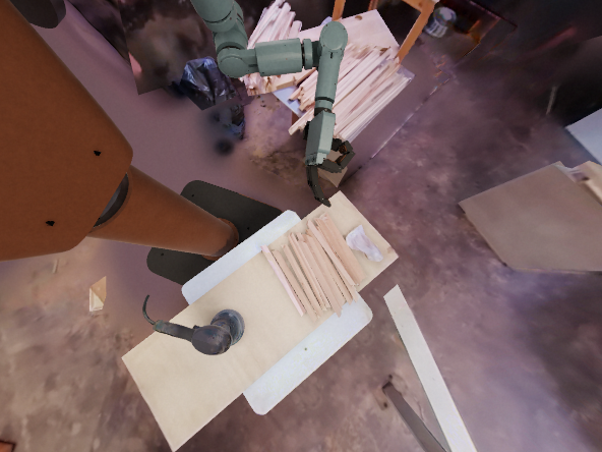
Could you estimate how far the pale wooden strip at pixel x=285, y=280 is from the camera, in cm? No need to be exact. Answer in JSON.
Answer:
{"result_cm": 72}
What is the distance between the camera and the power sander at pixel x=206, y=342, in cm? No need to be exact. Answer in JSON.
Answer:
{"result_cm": 55}
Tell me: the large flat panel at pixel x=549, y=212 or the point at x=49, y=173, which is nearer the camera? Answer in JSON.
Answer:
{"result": "point at x=49, y=173"}
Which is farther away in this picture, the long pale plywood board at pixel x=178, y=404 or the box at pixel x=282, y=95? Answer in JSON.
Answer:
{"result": "box"}
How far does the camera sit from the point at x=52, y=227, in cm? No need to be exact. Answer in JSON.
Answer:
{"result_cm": 25}
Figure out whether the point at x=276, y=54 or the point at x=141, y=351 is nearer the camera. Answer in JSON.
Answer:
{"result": "point at x=276, y=54"}
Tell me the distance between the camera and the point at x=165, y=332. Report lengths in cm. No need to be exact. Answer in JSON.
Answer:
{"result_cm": 57}
